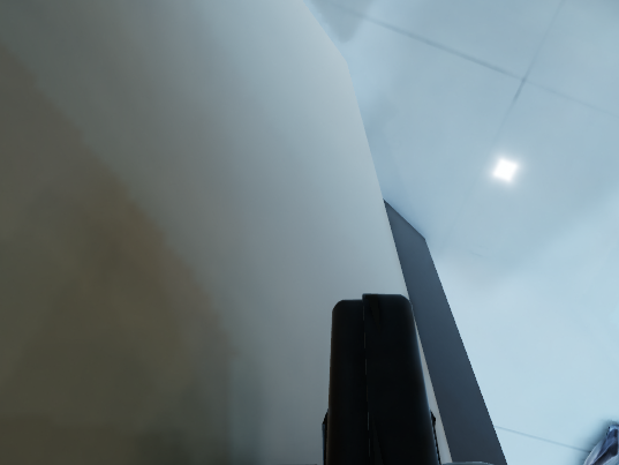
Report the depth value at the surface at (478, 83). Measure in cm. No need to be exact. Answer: 81 centimetres
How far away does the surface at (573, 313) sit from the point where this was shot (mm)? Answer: 974 millimetres
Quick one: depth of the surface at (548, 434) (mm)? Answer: 1093 millimetres
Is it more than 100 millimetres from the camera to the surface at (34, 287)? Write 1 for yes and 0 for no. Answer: 0
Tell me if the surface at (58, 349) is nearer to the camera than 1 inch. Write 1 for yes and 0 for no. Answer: 0
